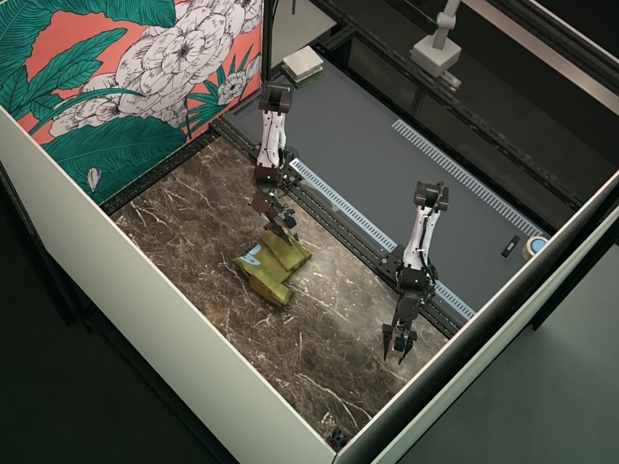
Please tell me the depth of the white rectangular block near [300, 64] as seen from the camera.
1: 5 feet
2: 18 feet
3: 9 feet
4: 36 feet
3
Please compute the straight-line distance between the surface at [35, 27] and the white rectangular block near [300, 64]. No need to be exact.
4 feet
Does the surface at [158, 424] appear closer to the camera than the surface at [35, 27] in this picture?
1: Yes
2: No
2
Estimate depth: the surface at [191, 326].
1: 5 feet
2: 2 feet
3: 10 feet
1
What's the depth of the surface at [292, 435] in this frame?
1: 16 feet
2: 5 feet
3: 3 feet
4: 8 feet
2
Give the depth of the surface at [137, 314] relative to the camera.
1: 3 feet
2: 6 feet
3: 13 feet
2
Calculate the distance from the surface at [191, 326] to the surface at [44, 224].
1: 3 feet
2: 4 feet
1
